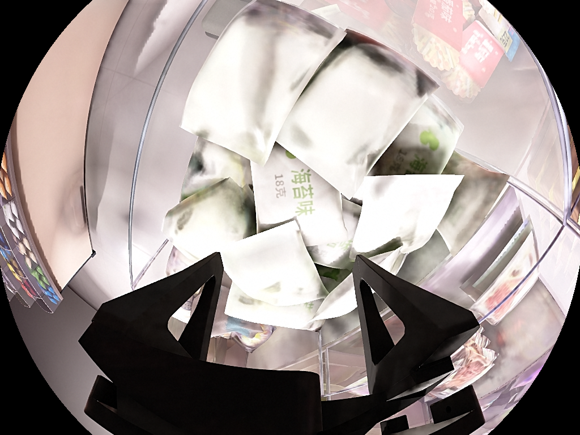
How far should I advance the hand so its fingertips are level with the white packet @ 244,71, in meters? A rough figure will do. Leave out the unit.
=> 0.04
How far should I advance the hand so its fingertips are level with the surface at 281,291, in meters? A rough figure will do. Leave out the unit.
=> 0.03
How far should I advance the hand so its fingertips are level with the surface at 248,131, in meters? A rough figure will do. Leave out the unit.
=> 0.04
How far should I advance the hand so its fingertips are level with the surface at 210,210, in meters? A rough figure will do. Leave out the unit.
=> 0.07
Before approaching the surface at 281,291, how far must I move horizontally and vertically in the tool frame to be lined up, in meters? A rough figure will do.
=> left by 0.01 and down by 0.06
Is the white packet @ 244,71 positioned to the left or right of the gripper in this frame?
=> left
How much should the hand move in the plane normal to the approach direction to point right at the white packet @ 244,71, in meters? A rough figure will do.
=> left by 0.03 and up by 0.11
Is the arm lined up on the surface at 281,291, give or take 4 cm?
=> no
